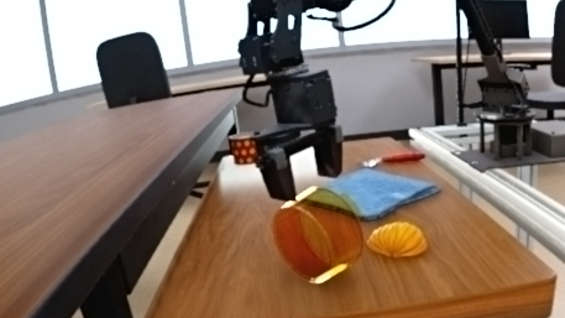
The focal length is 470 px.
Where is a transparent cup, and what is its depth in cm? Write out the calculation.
Location: (313, 238)
Opposite edges: (299, 195), (341, 270)
Apparent size = √((341 − 299)² + (270 − 195)²) = 86 px
True size ≈ 7.9 cm
Depth = focal length × true size ÷ apparent size = 470 × 7.9 ÷ 86 = 43.2 cm
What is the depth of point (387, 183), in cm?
66.5
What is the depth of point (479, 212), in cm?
55.6
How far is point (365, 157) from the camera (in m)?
0.892
